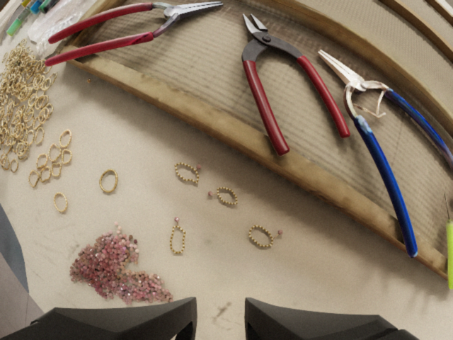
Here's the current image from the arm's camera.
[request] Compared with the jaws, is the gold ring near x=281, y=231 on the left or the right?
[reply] right
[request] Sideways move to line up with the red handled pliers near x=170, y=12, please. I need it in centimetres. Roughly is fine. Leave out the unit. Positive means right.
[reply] -4
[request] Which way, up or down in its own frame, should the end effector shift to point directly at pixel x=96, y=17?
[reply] up
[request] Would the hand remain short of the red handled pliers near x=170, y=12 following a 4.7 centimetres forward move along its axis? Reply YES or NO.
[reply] NO.
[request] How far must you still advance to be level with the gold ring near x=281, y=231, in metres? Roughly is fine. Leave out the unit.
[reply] 0.04
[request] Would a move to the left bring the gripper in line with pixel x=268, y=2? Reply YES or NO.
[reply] NO.
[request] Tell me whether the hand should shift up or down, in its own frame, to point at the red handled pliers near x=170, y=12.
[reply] up
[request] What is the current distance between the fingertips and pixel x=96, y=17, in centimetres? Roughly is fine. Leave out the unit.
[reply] 23
